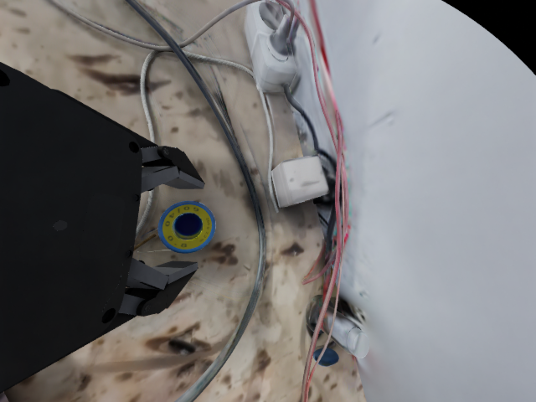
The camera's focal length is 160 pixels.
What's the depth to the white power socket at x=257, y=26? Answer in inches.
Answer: 8.1 in.
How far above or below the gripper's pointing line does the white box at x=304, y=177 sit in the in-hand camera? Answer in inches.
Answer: 2.3 in up.
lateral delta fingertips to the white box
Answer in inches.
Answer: 4.6 in to the right.
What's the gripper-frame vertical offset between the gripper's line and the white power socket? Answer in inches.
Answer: 10.0 in up.
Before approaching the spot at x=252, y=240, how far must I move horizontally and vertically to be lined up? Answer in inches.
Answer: 1.9 in to the right, 0.8 in down.
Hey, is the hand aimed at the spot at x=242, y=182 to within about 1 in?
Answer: No.
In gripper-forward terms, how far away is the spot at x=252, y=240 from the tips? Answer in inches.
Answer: 2.3 in.
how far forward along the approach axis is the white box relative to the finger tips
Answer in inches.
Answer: 1.8 in.
